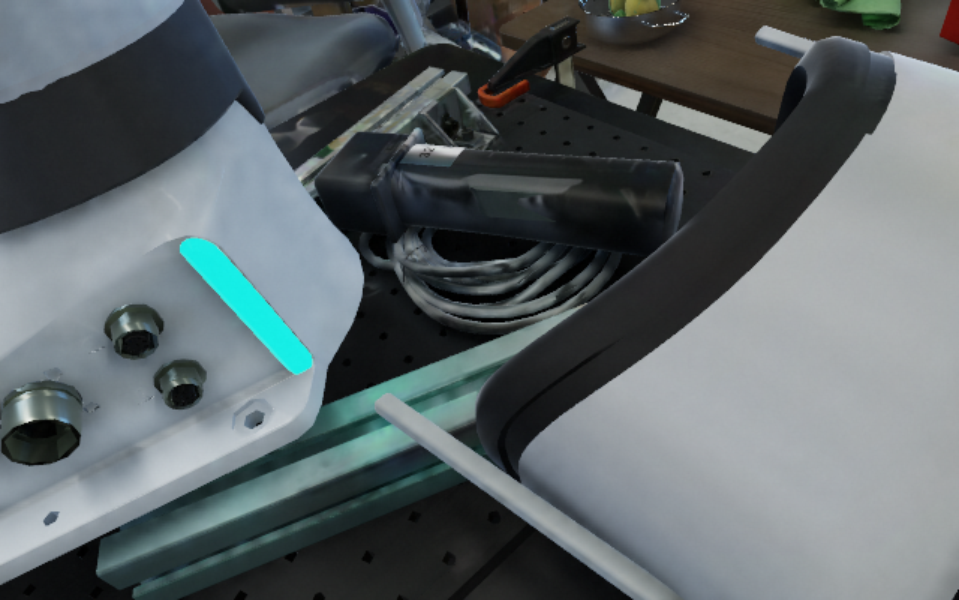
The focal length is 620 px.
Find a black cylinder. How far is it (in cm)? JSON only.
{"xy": [568, 209], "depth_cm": 31.8}
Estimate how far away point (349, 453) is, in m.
0.25
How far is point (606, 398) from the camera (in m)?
0.14
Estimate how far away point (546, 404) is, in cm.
14.8
